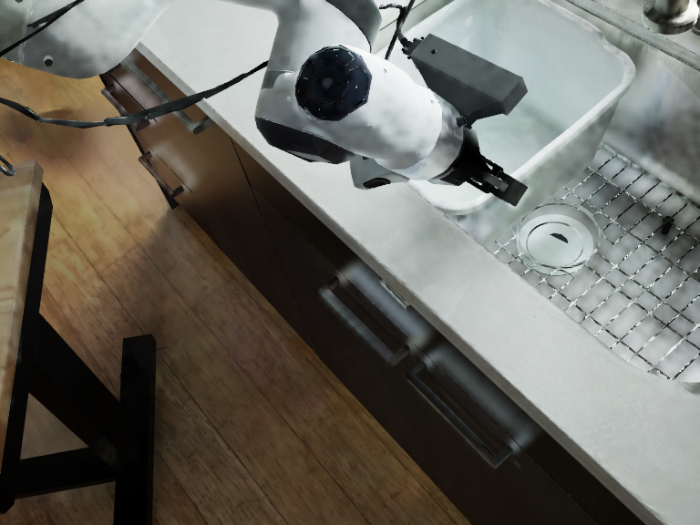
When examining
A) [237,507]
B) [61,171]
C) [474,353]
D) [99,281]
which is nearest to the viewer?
[474,353]

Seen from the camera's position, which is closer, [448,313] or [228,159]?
[448,313]

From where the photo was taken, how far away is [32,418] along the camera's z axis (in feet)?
6.113

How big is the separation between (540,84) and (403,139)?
589 mm

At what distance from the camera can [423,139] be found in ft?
2.348

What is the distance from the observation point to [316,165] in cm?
95.9

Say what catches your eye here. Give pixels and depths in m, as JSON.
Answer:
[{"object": "cupboard door", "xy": [489, 454], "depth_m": 0.945}, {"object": "sink bottom grid", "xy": [669, 222], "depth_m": 1.090}, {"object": "drawer", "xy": [169, 180], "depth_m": 1.927}]

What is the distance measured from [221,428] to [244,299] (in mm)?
356

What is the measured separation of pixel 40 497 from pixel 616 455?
4.817 ft

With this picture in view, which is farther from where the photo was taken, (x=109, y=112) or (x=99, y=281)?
(x=109, y=112)

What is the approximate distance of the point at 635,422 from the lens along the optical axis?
712 mm

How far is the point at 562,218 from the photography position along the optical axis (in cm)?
115.3

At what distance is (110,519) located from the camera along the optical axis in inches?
66.41

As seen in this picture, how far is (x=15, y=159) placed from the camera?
7.894ft

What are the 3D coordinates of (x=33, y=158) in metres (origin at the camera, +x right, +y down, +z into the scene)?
(-1.010, -0.333, 2.399)

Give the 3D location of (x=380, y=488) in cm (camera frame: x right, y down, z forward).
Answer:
(6.6, 49.0, 163.5)

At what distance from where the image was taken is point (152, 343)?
177.9 centimetres

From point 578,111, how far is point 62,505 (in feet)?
4.596
